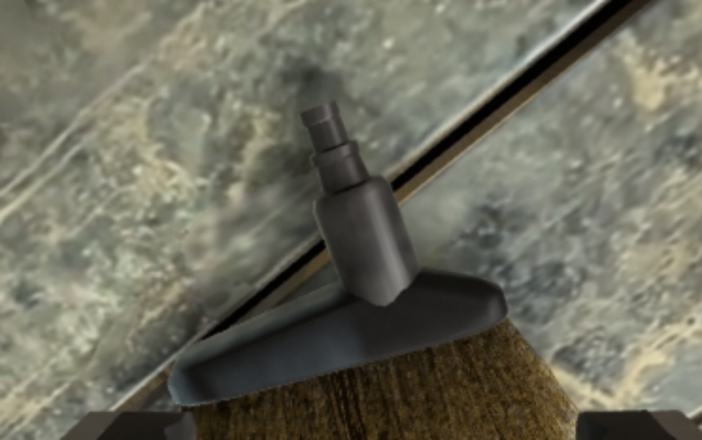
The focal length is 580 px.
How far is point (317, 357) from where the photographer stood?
229mm

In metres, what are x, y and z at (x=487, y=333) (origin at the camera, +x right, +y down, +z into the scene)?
(0.056, 0.046, 0.229)

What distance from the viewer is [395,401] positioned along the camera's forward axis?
225mm

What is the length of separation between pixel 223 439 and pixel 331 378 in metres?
0.054

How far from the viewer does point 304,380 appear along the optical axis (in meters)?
0.237

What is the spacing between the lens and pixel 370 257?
0.709 ft

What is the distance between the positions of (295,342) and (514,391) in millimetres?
88

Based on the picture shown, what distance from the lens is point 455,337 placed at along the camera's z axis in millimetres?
221

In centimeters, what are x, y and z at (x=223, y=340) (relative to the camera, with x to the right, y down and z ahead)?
(-5.1, 5.0, 24.2)

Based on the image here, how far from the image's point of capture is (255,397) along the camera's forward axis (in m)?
0.240

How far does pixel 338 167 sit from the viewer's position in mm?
218

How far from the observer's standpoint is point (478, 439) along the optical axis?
220mm

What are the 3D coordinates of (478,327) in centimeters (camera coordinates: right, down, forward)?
(5.0, 4.2, 22.0)

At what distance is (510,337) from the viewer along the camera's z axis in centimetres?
22.5
